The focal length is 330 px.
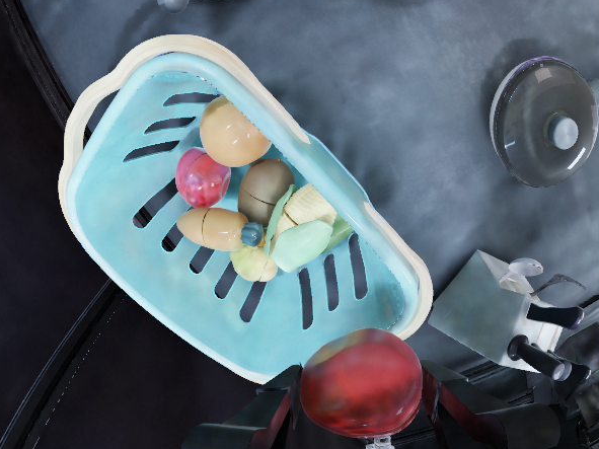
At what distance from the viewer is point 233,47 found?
25.2 centimetres

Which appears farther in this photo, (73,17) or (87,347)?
(73,17)

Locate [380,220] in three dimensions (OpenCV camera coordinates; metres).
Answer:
(0.047, -0.002, 0.186)

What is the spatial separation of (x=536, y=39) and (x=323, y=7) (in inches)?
7.64

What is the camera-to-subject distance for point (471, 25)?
21.4 cm

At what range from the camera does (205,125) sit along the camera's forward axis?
235mm

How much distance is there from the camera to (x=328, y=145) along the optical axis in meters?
0.288

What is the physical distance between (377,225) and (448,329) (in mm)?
203

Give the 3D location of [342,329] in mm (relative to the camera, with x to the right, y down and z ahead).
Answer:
(33, 85, 254)

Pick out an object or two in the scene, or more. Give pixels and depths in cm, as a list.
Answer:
- orange carrot (225, 221): 25.9 cm
- pan lid (565, 104): 19.2 cm
- red fruit (352, 388): 11.5 cm

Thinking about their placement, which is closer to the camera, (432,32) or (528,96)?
(528,96)

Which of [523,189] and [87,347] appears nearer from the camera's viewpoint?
[87,347]

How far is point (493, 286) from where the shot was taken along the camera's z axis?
10.61 inches

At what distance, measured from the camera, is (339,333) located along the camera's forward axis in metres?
0.254

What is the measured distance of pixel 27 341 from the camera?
0.624 ft

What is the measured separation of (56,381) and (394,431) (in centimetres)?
23.8

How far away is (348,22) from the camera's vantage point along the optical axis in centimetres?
23.1

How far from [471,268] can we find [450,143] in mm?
137
